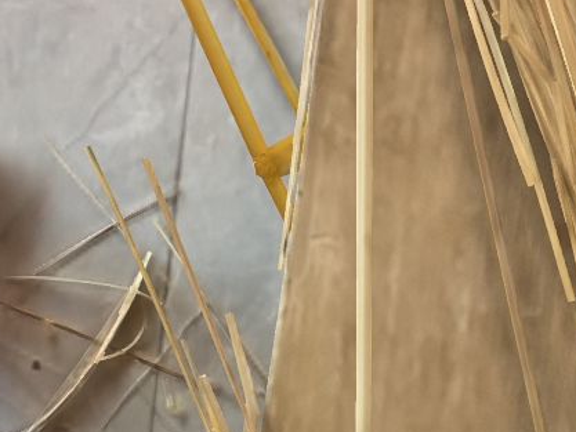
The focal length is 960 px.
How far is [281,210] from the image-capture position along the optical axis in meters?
0.48

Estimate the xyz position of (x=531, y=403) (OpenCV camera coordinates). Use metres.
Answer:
(0.073, 0.056, 0.285)

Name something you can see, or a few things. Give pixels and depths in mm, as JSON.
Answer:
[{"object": "thin pale wooden stick", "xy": [365, 264], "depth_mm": 152}]

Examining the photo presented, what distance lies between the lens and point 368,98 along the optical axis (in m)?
0.15

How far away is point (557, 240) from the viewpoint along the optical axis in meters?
0.29

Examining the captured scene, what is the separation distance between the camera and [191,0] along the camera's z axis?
1.583 feet

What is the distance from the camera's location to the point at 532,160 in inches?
11.24

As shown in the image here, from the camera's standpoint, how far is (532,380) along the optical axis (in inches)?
11.17

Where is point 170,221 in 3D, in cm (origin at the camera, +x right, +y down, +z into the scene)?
(-3.4, 0.2, 28.6)

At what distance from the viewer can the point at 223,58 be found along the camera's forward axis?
0.48 meters

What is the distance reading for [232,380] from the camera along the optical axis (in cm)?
29.5
